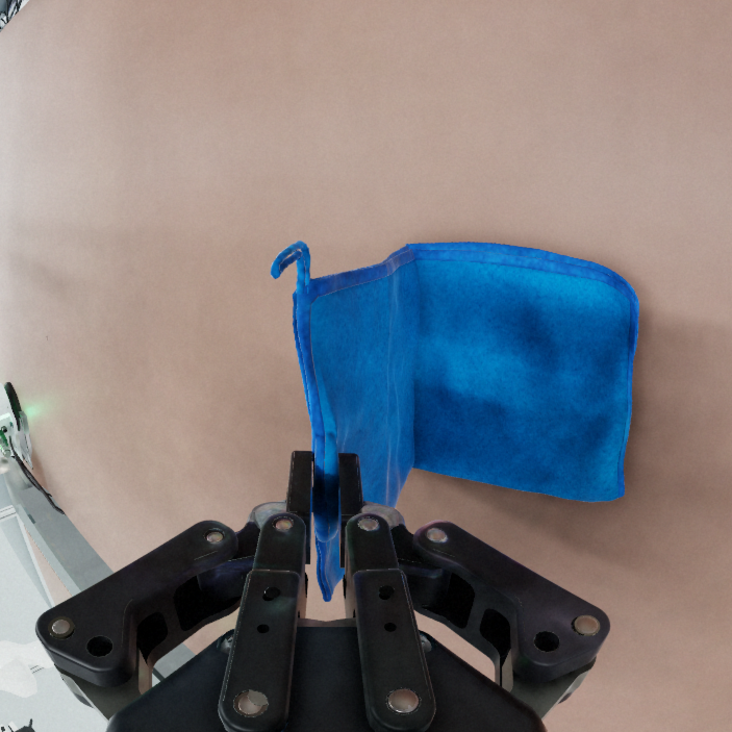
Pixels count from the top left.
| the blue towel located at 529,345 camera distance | 25.8 centimeters |
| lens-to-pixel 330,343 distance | 16.9 centimeters |
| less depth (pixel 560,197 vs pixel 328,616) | pixel 560,197 |
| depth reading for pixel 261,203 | 34.3 centimeters |
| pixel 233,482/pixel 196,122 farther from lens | pixel 233,482 |
